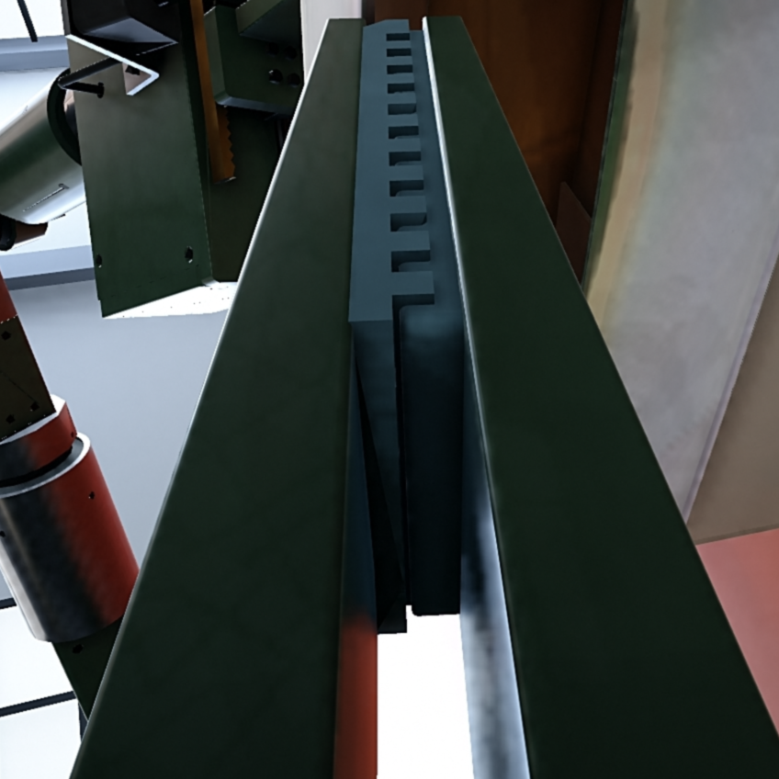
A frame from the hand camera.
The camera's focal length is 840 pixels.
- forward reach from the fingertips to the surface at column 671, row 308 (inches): 1.4
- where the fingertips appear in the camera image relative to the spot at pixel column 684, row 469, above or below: above
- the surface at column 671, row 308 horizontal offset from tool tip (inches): 1.8 to the right
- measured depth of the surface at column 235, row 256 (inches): 9.4
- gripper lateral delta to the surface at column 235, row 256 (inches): 1.8 to the left
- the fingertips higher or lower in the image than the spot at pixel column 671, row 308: higher
